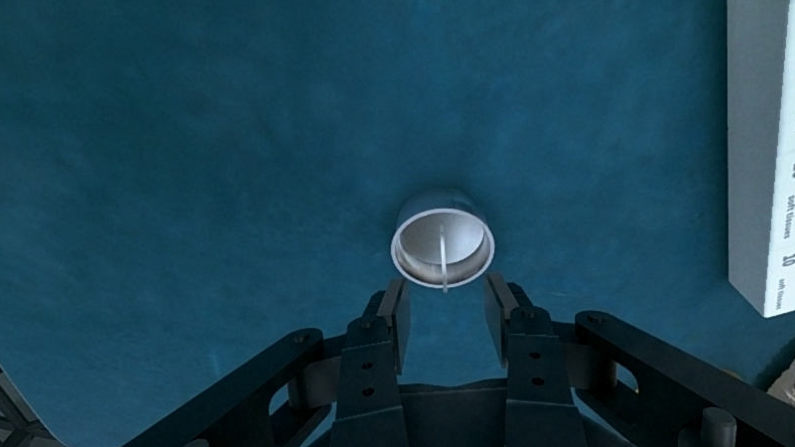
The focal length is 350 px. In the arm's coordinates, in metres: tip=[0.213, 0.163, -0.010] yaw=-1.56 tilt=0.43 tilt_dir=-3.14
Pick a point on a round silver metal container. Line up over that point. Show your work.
Round silver metal container: at (452, 223)
Where the gripper would land: (442, 235)
Gap right in the picture ≈ 0.005 m
Gap up in the picture ≈ 0.008 m
Picture right, in the arm's axes = (cos(yaw), sin(yaw)) = (cos(-1.56), sin(-1.56)) = (0.011, -1.000)
Picture up, in the arm's axes = (-sin(yaw), cos(yaw)) = (1.000, 0.011)
Move = gap right × picture right + gap up × picture up = 0.005 × (0.011, -1.000) + 0.008 × (1.000, 0.011) = (0.008, -0.005) m
Target = tip + move = (0.213, 0.163) + (0.008, -0.005) = (0.221, 0.158) m
Length of the move = √(0.008² + (-0.005)²) = 0.009 m
Lined up to begin with (within 0.02 m)? 0.009 < 0.02, so yes
